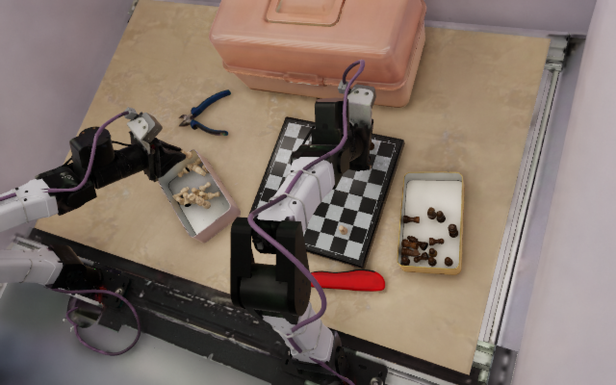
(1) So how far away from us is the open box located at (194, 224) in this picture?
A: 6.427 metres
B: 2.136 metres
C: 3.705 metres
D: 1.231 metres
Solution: D
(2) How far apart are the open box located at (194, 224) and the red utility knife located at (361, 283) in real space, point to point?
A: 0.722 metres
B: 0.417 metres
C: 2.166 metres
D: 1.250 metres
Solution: B
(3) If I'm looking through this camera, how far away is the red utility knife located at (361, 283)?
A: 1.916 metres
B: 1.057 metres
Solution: B
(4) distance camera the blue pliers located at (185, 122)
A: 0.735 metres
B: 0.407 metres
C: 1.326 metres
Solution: C
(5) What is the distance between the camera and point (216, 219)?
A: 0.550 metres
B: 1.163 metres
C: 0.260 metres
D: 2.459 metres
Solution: B
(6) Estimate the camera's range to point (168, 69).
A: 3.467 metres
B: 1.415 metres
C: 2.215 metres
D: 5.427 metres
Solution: B
